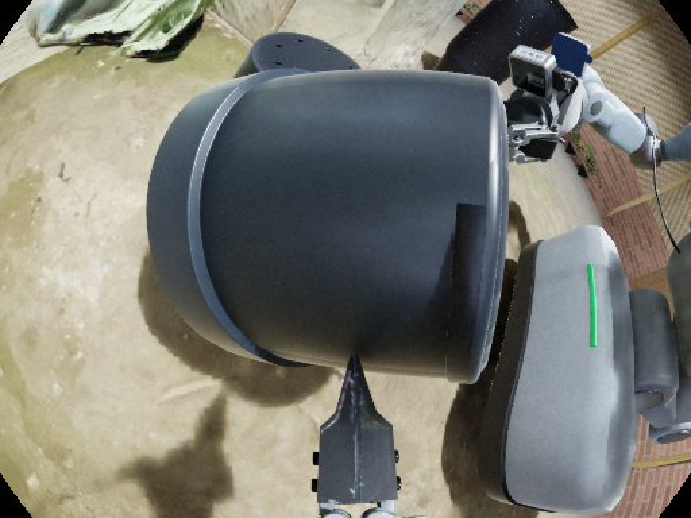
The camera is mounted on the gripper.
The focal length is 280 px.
Checking: how far is the surface at (524, 234) from the black plastic pot at (302, 255)? Use a full sentence.
Answer:
The distance from the surface at (524, 234) to the black plastic pot at (302, 255) is 0.891 m.
Please tell me the depth of the black plastic pot at (302, 255) as seen from the camera. Use a full sentence.
Answer:
The z-distance from the camera to the black plastic pot at (302, 255) is 0.094 m.
How far from the camera would you say the surface at (311, 416) is? Use a full sentence.
Answer:
The depth of the surface at (311, 416) is 0.299 m.
distance camera the surface at (524, 234)
Use a full sentence.
Answer:
The distance from the camera to the surface at (524, 234) is 0.764 m.
Am I right that the surface at (246, 479) is closer to the camera than the surface at (482, 391), or not? Reply YES or NO.
Answer:
YES
i need the depth for the surface at (443, 198)
Use a full sentence.
Answer:
In this image, the depth of the surface at (443, 198) is roughly 0.073 m.
